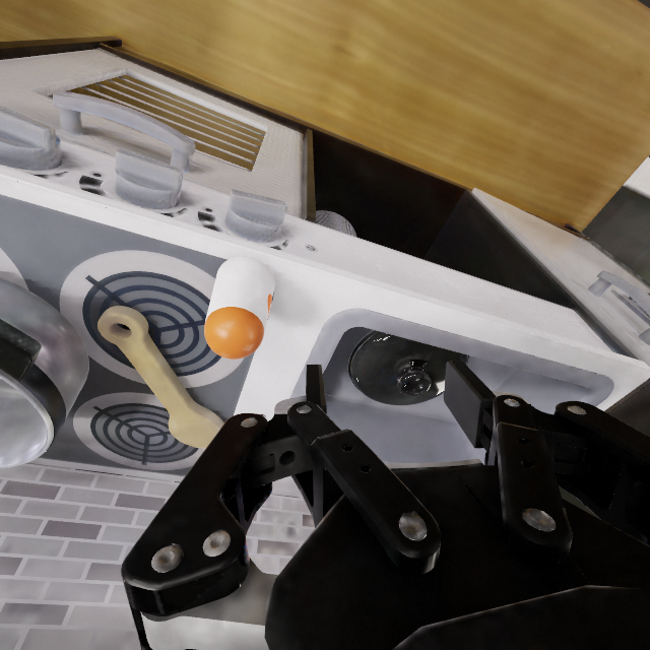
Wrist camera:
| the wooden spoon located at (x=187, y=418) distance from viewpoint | 283 mm. |
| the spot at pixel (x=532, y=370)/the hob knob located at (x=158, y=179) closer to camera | The hob knob located at (x=158, y=179). |
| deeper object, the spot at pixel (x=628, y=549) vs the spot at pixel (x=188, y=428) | The spot at pixel (x=188, y=428). |
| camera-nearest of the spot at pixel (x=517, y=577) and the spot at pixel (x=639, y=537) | The spot at pixel (x=517, y=577). |
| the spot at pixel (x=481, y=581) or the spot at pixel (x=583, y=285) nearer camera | The spot at pixel (x=481, y=581). |
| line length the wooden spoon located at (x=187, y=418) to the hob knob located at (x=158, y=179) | 175 mm. |
